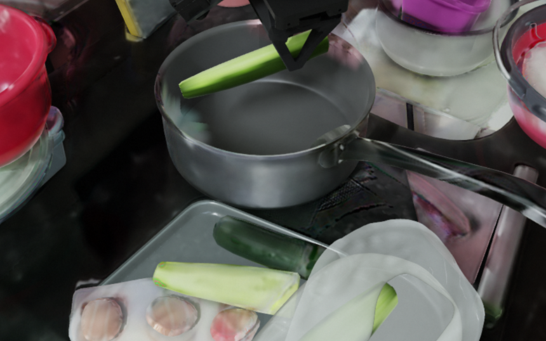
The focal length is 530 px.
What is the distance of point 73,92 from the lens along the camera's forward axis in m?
0.651

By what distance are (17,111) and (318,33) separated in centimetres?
26.7

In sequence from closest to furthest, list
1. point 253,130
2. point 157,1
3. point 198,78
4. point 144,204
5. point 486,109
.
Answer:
point 198,78 → point 144,204 → point 253,130 → point 157,1 → point 486,109

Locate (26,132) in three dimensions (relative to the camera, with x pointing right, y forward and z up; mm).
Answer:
(-215, 456, 33)

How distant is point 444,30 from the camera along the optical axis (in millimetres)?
840

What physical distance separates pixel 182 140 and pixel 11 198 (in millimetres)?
163

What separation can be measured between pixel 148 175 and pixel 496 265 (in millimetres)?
350

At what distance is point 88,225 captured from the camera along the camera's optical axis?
0.521 metres

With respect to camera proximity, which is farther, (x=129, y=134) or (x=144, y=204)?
(x=129, y=134)

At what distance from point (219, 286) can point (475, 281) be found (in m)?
0.230

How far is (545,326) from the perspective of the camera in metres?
0.454

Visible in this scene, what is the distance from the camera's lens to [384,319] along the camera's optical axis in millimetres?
436

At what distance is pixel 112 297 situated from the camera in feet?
1.493

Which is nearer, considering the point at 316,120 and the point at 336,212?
the point at 336,212

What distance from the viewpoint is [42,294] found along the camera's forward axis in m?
0.472

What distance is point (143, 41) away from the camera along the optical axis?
71.9cm

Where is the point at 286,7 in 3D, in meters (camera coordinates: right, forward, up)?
(0.011, 0.424, 0.130)

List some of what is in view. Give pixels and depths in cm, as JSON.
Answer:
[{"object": "peeled cucumber", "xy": [223, 289], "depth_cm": 44.9}, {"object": "dark green whole cucumber", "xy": [231, 230], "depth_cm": 47.7}]
